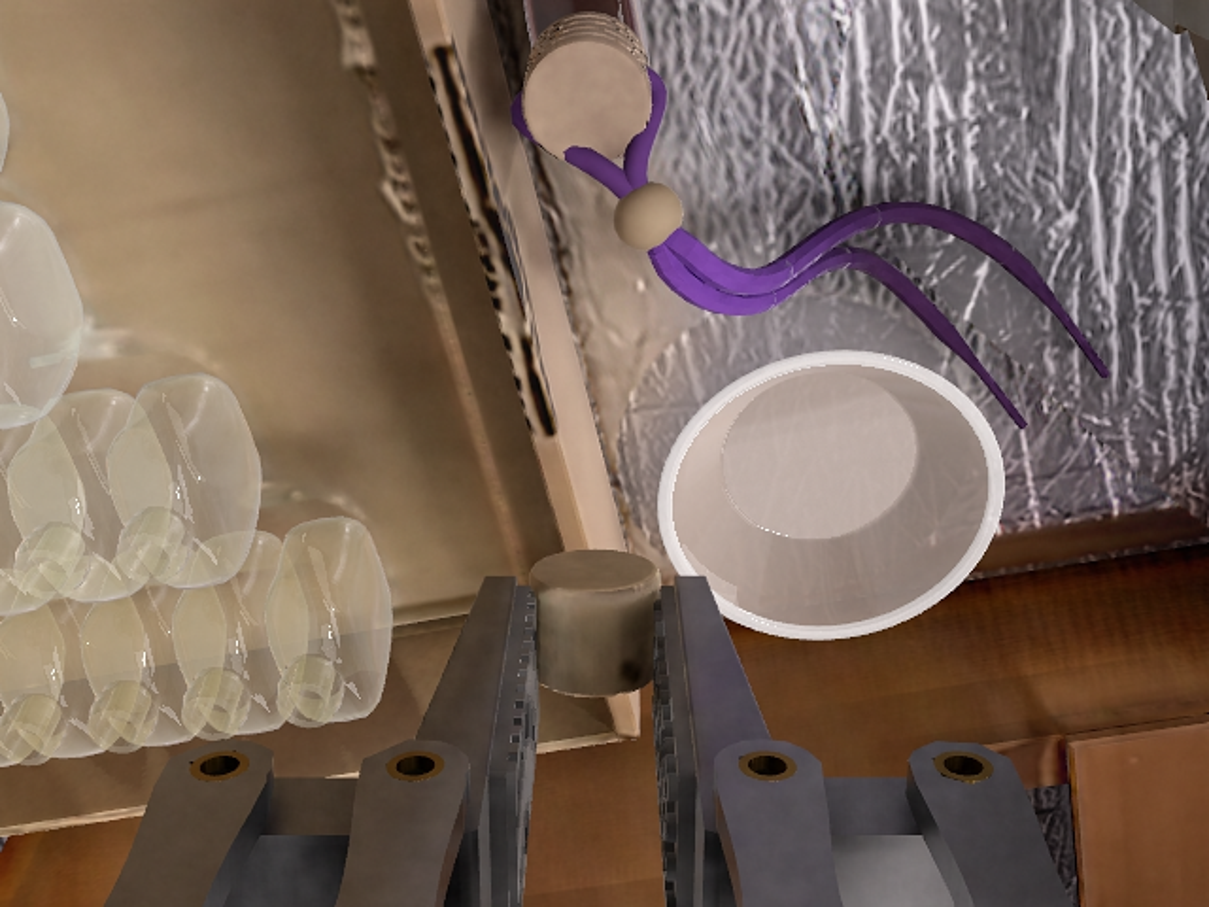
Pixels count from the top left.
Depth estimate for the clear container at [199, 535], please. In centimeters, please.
26.3 cm
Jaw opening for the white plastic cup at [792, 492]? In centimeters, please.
7.0 cm
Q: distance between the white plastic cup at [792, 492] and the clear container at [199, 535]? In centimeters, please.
12.4 cm
